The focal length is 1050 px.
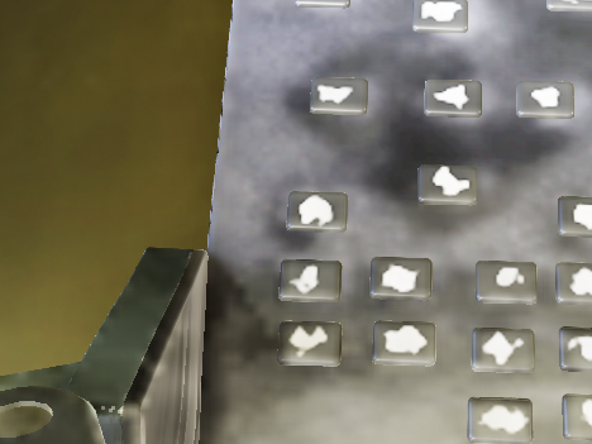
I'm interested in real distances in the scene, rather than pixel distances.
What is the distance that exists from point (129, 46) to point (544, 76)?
3.45 inches

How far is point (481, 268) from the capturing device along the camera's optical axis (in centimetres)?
12.0

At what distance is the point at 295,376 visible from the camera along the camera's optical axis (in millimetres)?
117

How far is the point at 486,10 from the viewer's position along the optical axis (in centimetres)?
13.4

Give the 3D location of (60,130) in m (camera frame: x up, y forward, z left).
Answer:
(0.016, 0.186, 0.040)

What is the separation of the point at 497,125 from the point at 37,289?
0.09m

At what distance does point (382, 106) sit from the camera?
0.13m

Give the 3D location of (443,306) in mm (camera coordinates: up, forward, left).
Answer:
(-10, 119, -17)

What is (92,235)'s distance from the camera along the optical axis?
0.584 ft

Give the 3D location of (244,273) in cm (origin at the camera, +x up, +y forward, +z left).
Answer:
(-0.6, 12.3, 0.6)

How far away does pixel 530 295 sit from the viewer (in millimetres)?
118

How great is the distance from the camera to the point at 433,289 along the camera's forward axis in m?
0.12

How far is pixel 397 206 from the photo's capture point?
0.408ft

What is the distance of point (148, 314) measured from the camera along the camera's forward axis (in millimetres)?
106

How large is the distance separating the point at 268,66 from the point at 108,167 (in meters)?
0.06
